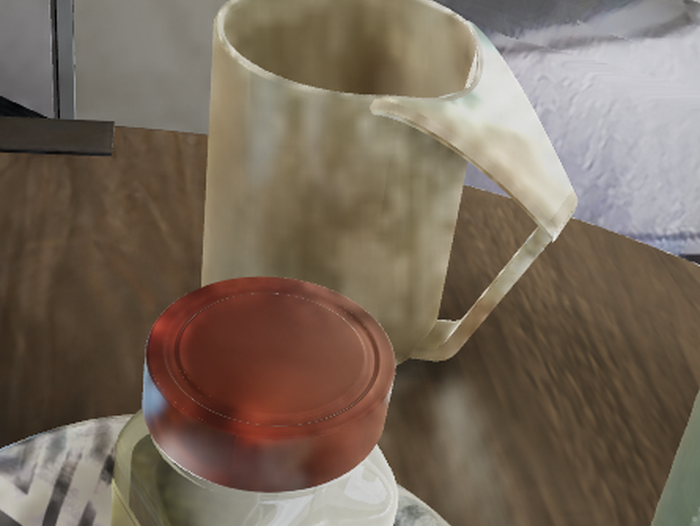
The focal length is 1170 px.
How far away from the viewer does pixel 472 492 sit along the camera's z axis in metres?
0.335

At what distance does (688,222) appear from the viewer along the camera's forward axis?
136.2 centimetres

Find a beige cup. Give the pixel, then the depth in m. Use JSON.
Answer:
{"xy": [362, 177], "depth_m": 0.315}

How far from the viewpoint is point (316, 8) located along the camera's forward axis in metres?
0.365

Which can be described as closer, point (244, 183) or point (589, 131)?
point (244, 183)

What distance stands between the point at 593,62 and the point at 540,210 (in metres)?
1.154

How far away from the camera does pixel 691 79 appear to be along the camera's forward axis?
1.377 metres

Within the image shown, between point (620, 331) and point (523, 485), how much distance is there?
0.288 ft

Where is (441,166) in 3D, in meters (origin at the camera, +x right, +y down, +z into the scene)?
(0.025, -0.027, 0.326)

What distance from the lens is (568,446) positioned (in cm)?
35.4

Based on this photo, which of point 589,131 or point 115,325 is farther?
point 589,131

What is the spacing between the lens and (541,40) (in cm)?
145.6

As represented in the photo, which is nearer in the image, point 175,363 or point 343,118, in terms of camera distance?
point 175,363

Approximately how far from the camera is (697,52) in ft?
4.537

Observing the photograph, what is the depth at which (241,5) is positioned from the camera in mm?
345

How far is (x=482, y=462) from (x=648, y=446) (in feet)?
0.178

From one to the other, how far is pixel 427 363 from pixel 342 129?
0.336ft

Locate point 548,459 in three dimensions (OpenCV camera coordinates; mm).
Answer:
(59, 58, 349)
